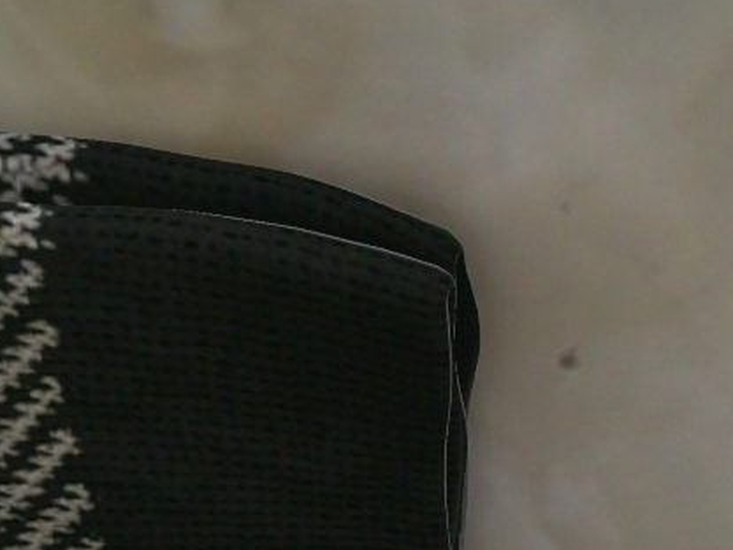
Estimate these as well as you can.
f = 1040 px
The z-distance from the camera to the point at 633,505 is 10.9 cm.
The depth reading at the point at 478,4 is 8.9 cm.
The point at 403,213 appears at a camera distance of 9.0 cm.
